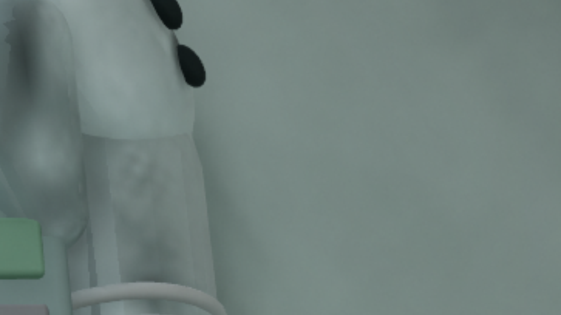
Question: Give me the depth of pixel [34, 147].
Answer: ~28.3 cm

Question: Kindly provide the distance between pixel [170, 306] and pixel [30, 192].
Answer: ~3.1 cm

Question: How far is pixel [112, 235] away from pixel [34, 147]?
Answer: ~2.2 cm

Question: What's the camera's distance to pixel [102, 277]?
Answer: ~28.9 cm

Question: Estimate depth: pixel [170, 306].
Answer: ~29.0 cm

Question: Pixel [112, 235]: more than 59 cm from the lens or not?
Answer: no

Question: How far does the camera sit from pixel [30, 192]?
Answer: ~28.4 cm

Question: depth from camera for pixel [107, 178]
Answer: ~29.8 cm

